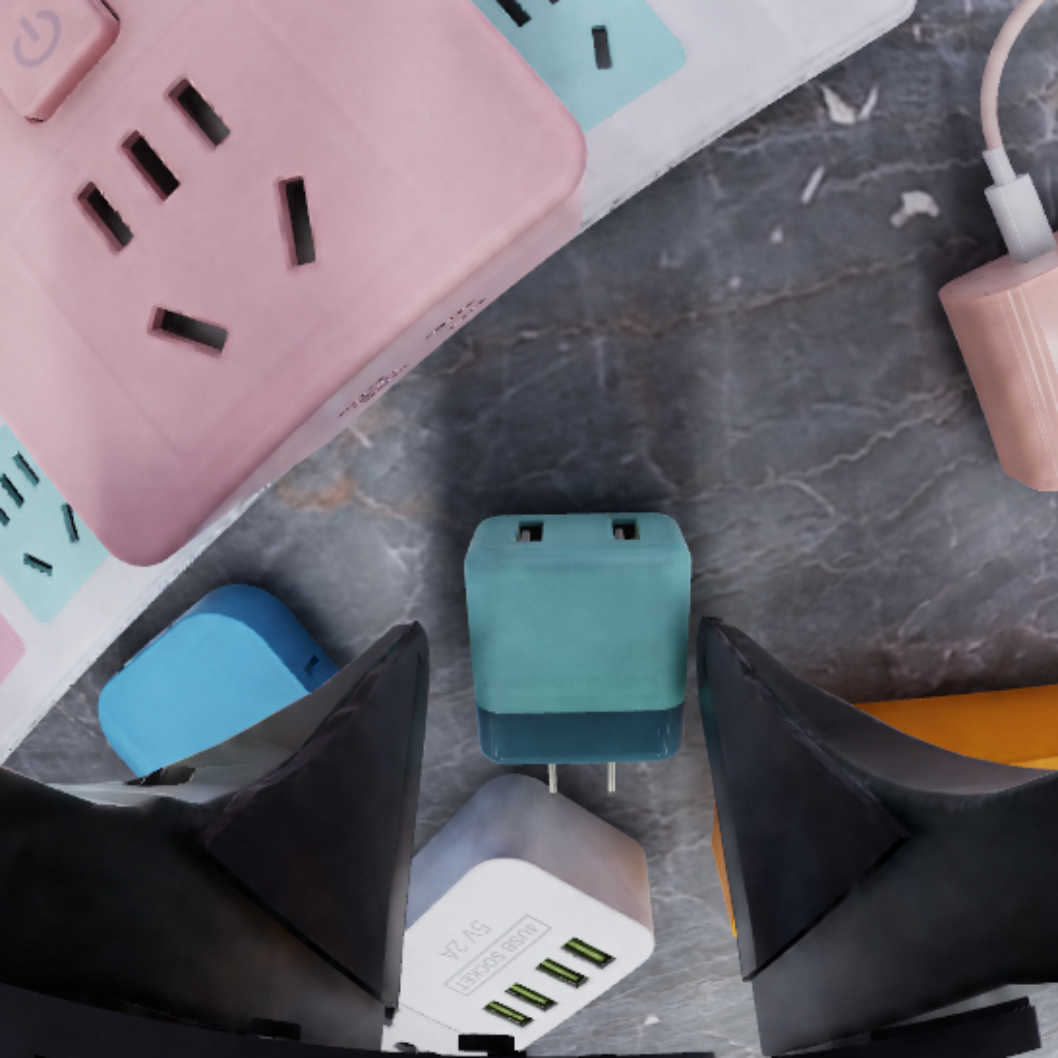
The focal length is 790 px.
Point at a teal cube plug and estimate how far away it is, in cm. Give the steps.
Pixel: (567, 639)
Edges: (576, 514), (581, 763)
Apparent size = sqrt((581 - 576)^2 + (763 - 514)^2) = 249 px
Actual size ≈ 4.8 cm
Distance = focal length * actual size / apparent size = 790 * 4.8 / 249 = 15.2 cm
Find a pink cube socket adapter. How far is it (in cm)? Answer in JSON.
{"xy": [258, 207], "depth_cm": 5.7}
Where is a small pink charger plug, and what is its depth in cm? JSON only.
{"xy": [1049, 331], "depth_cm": 12.1}
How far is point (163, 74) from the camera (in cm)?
5.2
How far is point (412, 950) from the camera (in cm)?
16.5
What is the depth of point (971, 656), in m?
0.174
